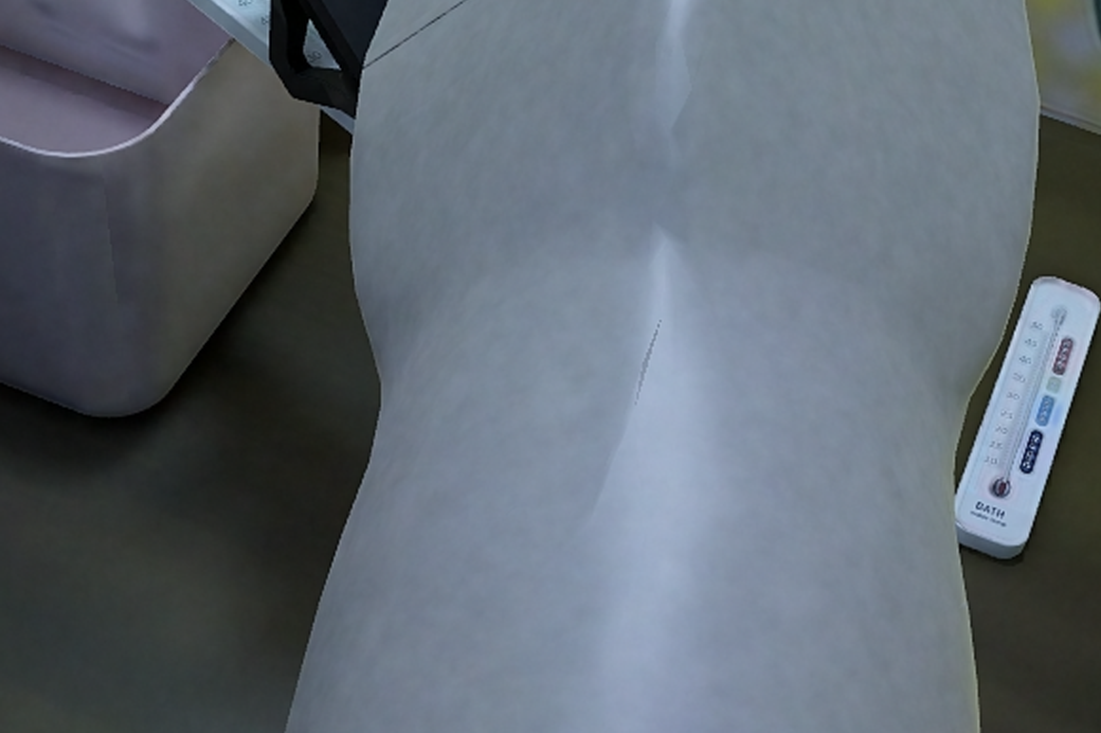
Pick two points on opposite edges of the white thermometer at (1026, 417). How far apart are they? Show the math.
True span ≈ 2.9 cm
Edges: (989, 405), (1062, 429)
Span in pixels = sqrt((1062 - 989)^2 + (429 - 405)^2) = 77 px
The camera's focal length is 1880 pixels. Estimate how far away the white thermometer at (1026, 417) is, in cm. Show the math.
Depth = focal length * true span / span in pixels = 1880 * 2.9 / 77 = 70.8 cm
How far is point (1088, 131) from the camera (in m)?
0.85
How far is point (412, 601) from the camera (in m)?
0.25
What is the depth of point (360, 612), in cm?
25.5
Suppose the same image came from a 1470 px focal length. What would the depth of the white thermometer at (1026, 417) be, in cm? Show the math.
Depth = focal length * true span / span in pixels = 1470 * 2.9 / 77 = 55.4 cm
